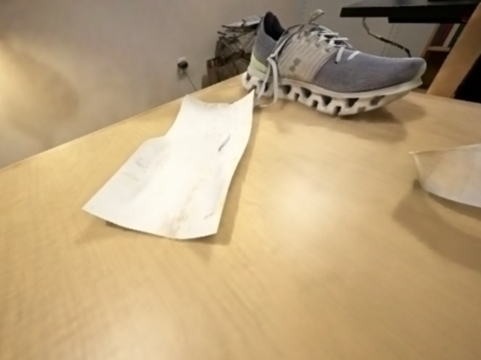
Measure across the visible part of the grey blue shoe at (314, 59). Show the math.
Physical size ≈ 23.6 cm
Opposite edges: (255, 43), (416, 87)
Size in the image = √((416 − 255)² + (87 − 43)²) = 167 px
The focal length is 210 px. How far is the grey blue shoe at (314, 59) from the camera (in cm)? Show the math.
Depth = focal length × physical size ÷ size in the image = 210 × 23.6 ÷ 167 = 29.7 cm
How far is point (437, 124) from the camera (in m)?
0.269
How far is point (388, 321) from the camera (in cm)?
12.8
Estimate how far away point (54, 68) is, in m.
1.261
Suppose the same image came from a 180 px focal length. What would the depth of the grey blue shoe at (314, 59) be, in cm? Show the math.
Depth = focal length × physical size ÷ size in the image = 180 × 23.6 ÷ 167 = 25.4 cm
